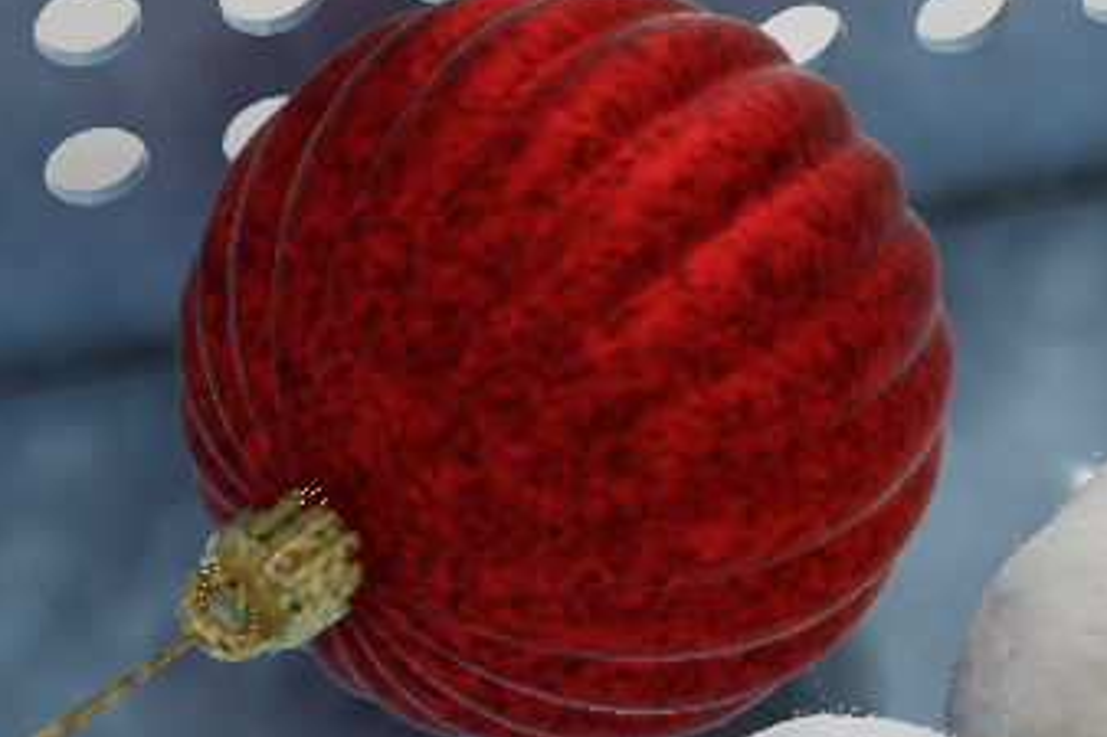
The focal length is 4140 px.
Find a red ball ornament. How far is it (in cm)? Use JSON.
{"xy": [643, 440], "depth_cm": 28.5}
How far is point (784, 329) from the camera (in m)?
0.289
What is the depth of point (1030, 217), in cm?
36.1
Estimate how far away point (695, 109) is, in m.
0.292
